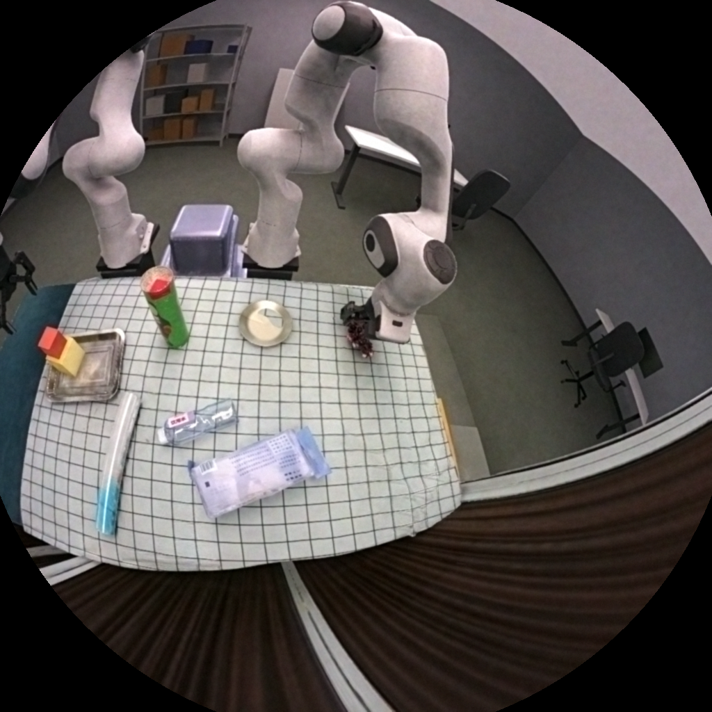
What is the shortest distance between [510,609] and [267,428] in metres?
0.53

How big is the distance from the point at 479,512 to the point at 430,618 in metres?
0.31

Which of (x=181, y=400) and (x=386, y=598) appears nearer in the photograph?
(x=386, y=598)

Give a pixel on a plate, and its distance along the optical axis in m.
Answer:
[249, 318], 0.628 m

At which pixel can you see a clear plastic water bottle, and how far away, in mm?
[174,427], 400 mm

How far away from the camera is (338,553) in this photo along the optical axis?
1.447 ft

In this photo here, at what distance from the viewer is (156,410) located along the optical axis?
17.41 inches

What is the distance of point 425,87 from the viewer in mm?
209

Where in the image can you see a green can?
(178, 336)

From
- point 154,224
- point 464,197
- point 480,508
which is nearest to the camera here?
point 480,508

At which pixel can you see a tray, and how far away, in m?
(107, 355), 0.434 m

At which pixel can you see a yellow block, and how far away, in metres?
(74, 353), 0.363 metres

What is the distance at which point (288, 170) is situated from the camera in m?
0.47

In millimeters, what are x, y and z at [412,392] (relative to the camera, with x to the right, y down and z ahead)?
(154, 99, 699)

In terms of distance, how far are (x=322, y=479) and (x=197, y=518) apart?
0.28 m

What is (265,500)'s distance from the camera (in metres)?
0.45

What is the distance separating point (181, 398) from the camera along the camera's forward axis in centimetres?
47.8

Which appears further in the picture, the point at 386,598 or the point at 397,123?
the point at 386,598

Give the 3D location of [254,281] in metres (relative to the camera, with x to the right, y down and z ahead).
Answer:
(-0.285, -0.211, 0.685)

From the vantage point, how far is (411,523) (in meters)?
0.52

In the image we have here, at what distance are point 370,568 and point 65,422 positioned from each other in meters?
0.77

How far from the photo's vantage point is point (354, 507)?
19.79 inches
